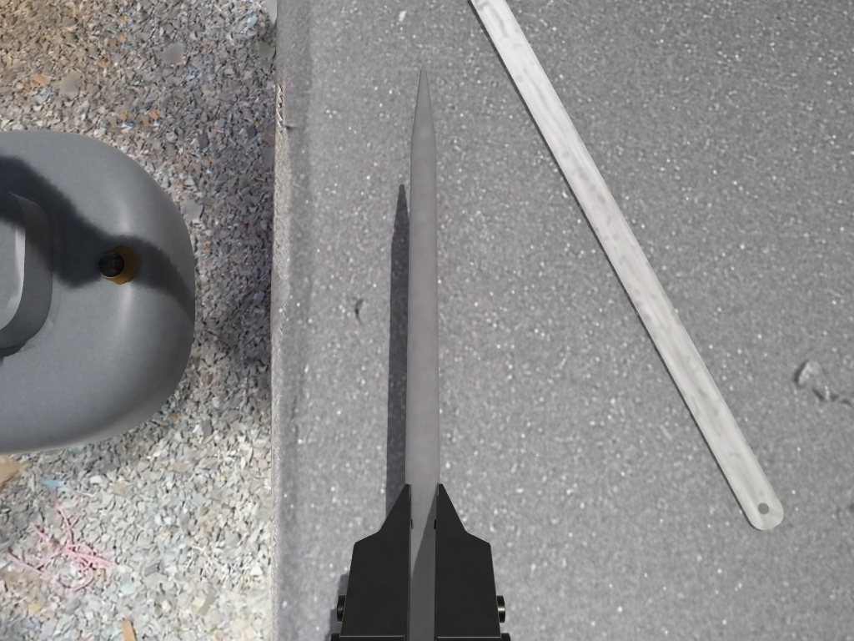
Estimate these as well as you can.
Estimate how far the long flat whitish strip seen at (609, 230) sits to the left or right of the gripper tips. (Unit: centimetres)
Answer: right: 7.4
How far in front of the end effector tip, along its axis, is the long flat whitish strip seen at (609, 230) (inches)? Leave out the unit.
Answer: 3.4
